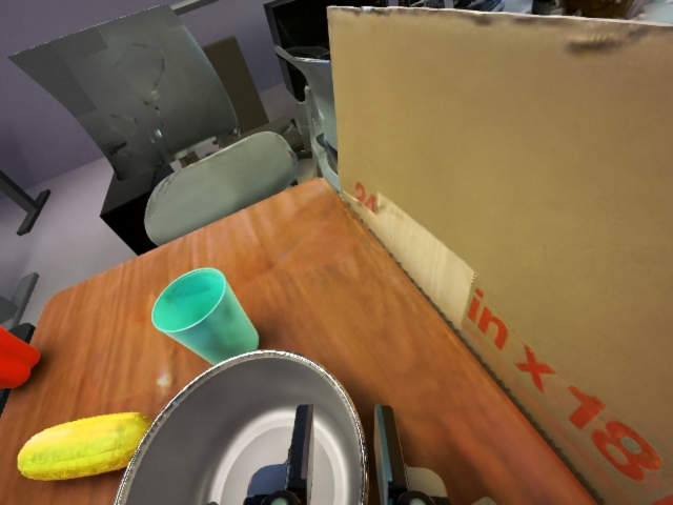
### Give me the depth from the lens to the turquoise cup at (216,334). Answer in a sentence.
The z-distance from the camera to the turquoise cup at (216,334) is 203 millimeters.

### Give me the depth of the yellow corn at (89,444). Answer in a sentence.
The z-distance from the camera to the yellow corn at (89,444) is 191 millimeters.

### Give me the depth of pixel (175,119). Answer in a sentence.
The z-distance from the camera to pixel (175,119) is 1110 millimeters.

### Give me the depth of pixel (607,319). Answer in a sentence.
The z-distance from the camera to pixel (607,319) is 142 millimeters.

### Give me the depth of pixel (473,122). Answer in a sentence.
The z-distance from the camera to pixel (473,122) is 178 millimeters.

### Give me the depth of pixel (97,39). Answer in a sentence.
The z-distance from the camera to pixel (97,39) is 950 millimeters.

